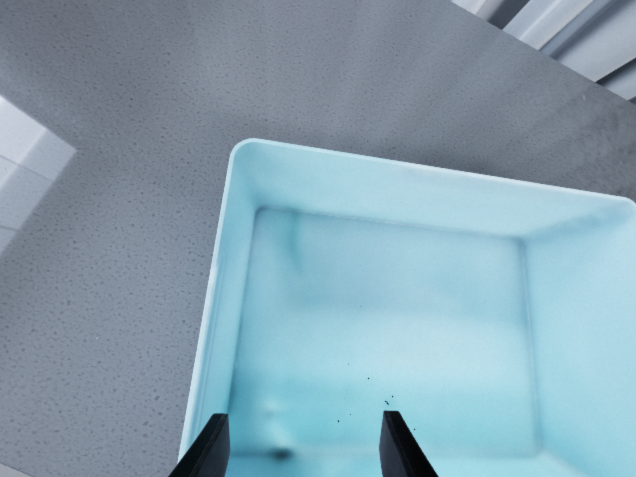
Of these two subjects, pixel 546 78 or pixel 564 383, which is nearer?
pixel 564 383

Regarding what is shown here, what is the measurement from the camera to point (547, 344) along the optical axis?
10.19 inches

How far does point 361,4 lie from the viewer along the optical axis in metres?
0.34

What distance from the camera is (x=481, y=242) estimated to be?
29.1cm

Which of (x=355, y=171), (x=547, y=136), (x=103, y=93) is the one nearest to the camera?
(x=355, y=171)

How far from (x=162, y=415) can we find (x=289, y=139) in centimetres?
28.1

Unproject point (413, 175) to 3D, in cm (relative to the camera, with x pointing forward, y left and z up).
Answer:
(19.2, -7.0, 4.6)

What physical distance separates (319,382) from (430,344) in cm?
11.5

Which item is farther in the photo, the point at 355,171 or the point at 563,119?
the point at 563,119

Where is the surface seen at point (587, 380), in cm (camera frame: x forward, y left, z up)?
(22.4, -23.2, -12.2)

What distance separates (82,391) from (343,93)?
0.38m

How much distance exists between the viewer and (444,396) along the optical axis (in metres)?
0.25

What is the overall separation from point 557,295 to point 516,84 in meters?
0.28

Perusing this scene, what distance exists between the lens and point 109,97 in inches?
10.43

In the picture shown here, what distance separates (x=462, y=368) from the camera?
259 mm

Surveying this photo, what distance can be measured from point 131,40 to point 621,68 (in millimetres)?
637

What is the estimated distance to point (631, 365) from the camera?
19.9 cm

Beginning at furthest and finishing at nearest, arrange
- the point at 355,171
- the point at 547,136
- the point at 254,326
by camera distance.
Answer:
the point at 547,136 → the point at 254,326 → the point at 355,171

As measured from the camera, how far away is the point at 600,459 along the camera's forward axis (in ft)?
0.69

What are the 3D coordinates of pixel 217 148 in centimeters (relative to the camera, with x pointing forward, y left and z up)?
(27.1, 10.4, 9.3)

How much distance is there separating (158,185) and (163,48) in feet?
0.52

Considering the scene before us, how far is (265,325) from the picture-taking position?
0.787 ft

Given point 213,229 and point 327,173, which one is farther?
point 213,229
